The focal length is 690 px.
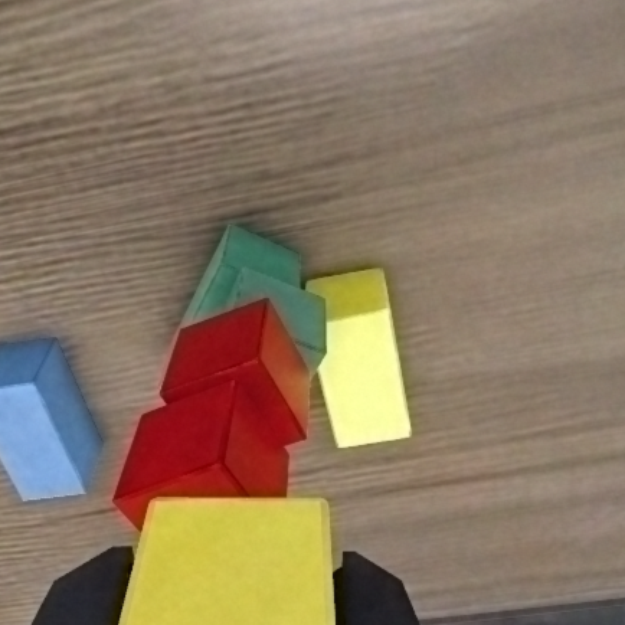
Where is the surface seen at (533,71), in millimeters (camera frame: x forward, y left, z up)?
(214, -69, 76)

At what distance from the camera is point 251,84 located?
0.215 m

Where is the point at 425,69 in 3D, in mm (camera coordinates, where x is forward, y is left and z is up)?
(213, -35, 76)

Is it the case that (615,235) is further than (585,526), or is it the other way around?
(585,526)

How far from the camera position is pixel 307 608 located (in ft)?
0.299

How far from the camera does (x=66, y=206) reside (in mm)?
239

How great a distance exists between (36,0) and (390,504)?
25.4cm

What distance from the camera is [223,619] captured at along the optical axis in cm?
9.0

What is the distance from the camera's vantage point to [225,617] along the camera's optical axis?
0.090 meters

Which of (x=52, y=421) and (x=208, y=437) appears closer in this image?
(x=208, y=437)

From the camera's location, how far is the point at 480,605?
1.220 ft

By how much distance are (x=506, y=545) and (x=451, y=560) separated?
0.093ft

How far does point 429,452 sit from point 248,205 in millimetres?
142

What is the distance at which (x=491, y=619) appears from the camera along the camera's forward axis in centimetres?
37.2

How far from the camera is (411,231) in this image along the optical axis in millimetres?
246

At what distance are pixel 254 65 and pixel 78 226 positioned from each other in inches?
3.42

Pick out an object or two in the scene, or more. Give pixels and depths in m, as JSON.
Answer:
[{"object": "blue block", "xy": [58, 437], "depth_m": 0.262}, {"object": "yellow block", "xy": [245, 569], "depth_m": 0.096}]

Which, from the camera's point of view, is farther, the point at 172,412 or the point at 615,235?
the point at 615,235
